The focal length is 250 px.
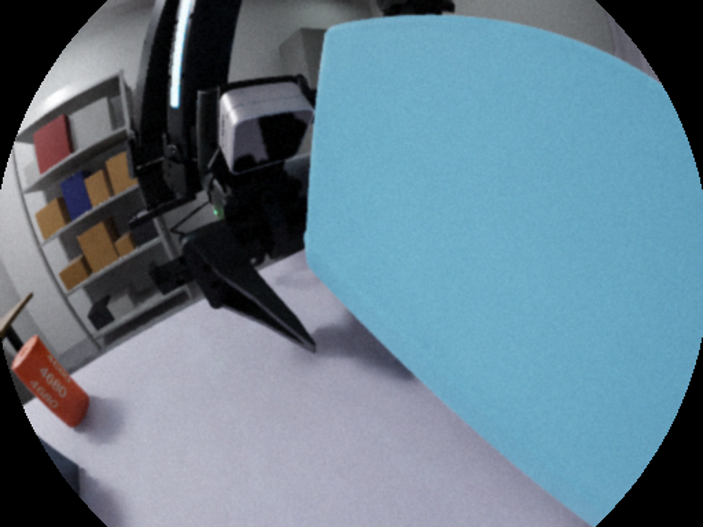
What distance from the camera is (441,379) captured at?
71 mm

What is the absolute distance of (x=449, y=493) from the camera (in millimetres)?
73

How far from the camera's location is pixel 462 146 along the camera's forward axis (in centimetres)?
4.2

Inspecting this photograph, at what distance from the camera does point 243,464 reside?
95mm

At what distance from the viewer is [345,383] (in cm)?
14.1

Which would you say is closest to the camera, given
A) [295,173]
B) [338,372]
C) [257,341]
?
[338,372]

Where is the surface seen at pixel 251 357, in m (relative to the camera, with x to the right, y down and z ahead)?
(-0.075, 0.071, 0.167)

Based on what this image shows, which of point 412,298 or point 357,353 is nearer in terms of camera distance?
point 412,298

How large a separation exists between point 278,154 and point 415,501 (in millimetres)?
190

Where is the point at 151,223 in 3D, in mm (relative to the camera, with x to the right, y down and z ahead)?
(-1417, -287, 1337)

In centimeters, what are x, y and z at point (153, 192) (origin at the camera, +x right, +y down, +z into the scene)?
(-30.5, -10.9, 28.3)

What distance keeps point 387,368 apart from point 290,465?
0.084m

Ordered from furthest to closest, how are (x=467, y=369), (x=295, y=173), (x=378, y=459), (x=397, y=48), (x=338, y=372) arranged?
1. (x=295, y=173)
2. (x=338, y=372)
3. (x=378, y=459)
4. (x=467, y=369)
5. (x=397, y=48)

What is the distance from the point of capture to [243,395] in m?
0.137

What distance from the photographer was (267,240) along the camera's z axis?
0.157 m

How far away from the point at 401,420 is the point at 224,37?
1.082ft

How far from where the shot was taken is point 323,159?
79mm

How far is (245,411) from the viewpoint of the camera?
0.417ft

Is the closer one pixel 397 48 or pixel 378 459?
pixel 397 48

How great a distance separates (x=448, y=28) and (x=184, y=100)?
0.234 m

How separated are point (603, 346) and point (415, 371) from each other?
0.064 metres

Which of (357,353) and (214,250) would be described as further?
(357,353)

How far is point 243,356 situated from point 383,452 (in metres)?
0.124
